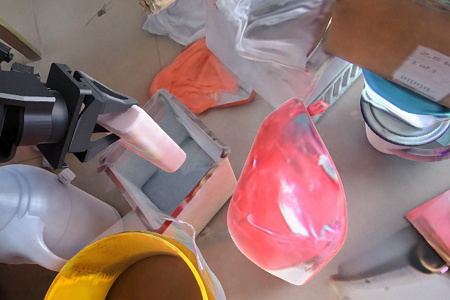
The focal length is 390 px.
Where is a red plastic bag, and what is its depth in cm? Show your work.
Pixel: (284, 198)
Edges: (243, 166), (346, 207)
Size in the image = √((346 - 243)² + (207 - 166)²) = 111 px
True size ≈ 17.7 cm
Distance from the camera = focal length × true size / size in the image = 390 × 17.7 / 111 = 62.2 cm
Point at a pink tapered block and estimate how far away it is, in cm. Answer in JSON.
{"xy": [130, 130], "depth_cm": 45.4}
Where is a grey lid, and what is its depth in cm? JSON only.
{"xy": [432, 132], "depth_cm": 68.5}
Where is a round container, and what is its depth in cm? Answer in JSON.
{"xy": [385, 143], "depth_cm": 73.4}
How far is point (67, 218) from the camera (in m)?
0.648
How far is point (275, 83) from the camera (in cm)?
74.5
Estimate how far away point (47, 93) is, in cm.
37.8
